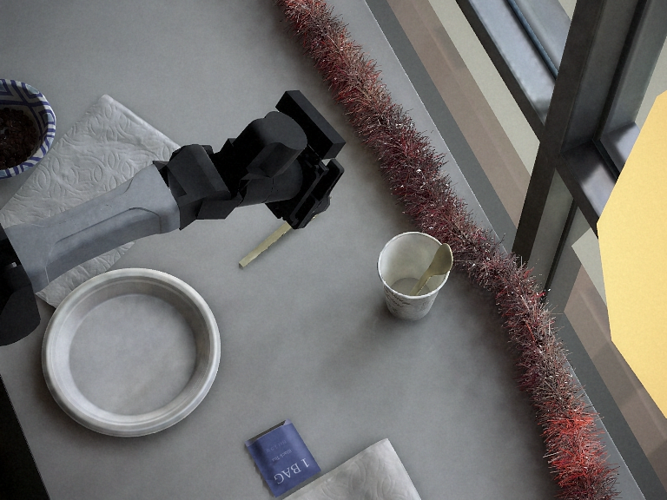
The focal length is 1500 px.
The white paper plate measures 22 cm across.
The blue packet measures 6 cm across.
The blue packet sits 185 cm from the camera.
The beige spoon near (x=445, y=255) lies at a distance from the blue packet near (x=276, y=452) of about 32 cm.
